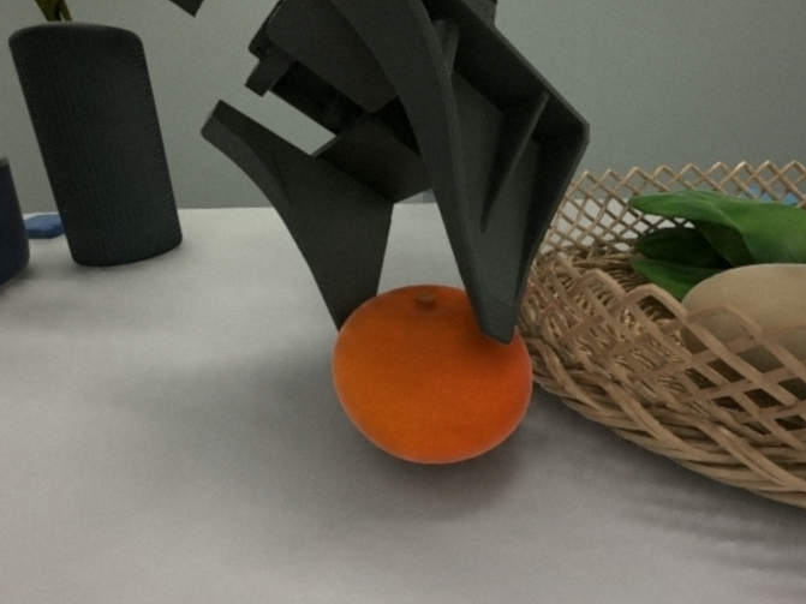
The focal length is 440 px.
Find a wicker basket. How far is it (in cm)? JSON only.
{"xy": [616, 377], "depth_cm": 15.7}
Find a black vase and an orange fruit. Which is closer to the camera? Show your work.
Black vase: pixel (114, 161), depth ≈ 36.0 cm
Orange fruit: pixel (425, 408), depth ≈ 13.3 cm
Depths: 13.3 < 36.0
Closer to the camera: orange fruit
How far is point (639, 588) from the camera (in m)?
0.12
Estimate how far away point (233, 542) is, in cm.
13.5
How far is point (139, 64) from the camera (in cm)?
37.1
